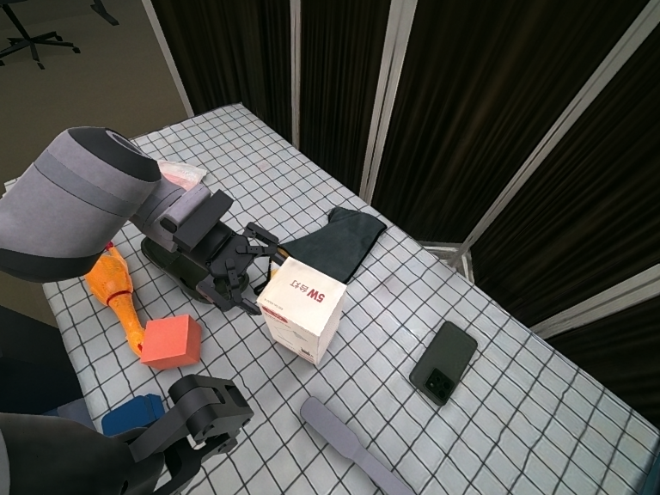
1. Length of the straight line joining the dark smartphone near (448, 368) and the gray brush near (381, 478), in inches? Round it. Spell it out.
Nine inches.
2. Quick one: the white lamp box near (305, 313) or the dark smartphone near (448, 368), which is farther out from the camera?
The dark smartphone.
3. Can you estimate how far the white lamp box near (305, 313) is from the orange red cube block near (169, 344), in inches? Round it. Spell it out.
Ten inches.
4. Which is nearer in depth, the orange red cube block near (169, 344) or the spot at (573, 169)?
The orange red cube block near (169, 344).
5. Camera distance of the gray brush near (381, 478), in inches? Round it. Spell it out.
Sixteen inches.
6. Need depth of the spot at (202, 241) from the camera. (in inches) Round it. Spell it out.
Sixteen inches.
